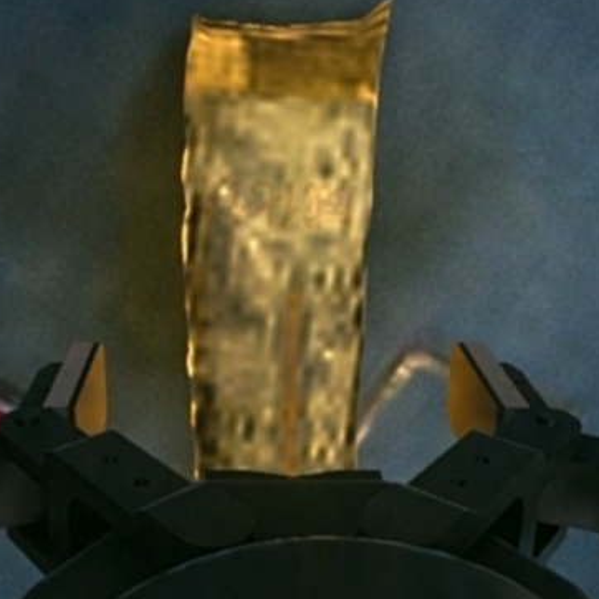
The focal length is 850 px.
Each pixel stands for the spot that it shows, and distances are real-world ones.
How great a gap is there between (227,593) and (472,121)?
0.644ft

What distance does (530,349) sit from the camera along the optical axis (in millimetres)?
278

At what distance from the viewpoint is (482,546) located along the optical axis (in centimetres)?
13.2

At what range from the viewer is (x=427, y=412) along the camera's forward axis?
0.283 meters

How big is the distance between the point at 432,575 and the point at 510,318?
0.197 m

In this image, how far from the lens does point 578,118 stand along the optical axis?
254 mm

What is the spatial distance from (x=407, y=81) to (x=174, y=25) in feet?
0.226

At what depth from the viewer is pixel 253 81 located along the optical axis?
0.677 ft

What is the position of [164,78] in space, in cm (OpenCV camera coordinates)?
(-3.9, -6.4, 24.0)

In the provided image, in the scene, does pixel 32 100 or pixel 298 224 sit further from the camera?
pixel 32 100

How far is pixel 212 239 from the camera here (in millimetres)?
212

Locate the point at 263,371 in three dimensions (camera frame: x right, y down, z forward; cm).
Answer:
(-1.0, 1.9, 22.6)

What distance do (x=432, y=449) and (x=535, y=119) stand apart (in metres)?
0.111

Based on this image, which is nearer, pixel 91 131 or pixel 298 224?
pixel 298 224

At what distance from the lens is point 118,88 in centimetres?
24.0

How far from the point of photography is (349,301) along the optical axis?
0.220 metres
